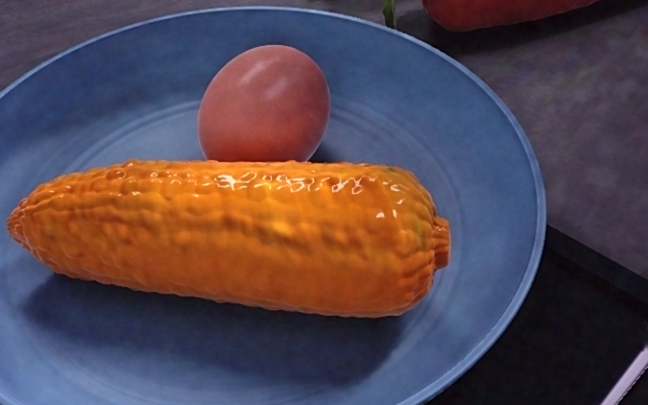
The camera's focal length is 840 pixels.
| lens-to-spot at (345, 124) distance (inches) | 12.9 |
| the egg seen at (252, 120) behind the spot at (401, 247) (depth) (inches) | 1.9 |
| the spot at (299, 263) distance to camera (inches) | 9.0 |
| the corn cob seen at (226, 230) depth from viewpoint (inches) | 9.1 |
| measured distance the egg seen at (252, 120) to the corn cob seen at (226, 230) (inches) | 2.1 |
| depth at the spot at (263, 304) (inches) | 9.7 |
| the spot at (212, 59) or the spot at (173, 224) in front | spot at (173, 224) |
